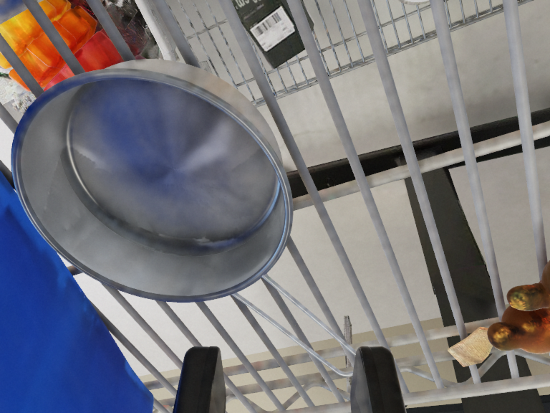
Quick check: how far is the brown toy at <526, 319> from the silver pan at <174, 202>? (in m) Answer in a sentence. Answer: I get 0.154 metres.
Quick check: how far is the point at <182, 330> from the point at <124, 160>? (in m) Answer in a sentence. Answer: I get 0.108 metres.
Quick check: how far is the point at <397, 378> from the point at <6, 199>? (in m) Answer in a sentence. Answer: I get 0.168 metres.
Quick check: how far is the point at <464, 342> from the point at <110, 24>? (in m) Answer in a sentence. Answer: I get 0.208 metres.
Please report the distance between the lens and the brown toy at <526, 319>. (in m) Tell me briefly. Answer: Looks like 0.179 metres.
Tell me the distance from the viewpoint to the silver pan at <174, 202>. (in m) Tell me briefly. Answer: Depth: 0.183 metres.
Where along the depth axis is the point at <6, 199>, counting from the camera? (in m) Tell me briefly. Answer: 0.179 metres from the camera.
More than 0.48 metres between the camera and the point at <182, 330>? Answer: No.
